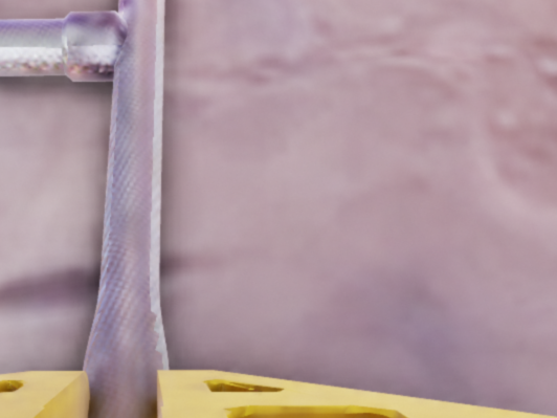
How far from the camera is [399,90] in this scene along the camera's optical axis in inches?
4.86

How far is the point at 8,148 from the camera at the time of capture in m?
0.115

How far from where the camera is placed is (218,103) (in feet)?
0.396

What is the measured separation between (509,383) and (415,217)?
21 millimetres

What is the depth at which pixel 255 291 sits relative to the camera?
106mm

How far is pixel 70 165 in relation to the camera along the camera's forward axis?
114 millimetres

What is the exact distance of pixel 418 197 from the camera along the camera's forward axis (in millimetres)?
114

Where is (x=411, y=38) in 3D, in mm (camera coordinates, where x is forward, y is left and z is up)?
(130, -17, 22)

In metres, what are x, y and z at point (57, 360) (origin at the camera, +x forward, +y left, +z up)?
(0.100, 0.022, -0.015)

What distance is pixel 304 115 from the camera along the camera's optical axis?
0.395 feet

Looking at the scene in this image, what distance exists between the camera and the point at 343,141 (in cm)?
11.8

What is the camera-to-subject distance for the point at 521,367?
0.339 feet

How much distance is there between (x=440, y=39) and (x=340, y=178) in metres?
0.028

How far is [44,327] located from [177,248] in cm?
1.6

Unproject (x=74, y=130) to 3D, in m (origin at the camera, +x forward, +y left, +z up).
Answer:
(0.117, 0.024, 0.009)

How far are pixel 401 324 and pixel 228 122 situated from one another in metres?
0.032
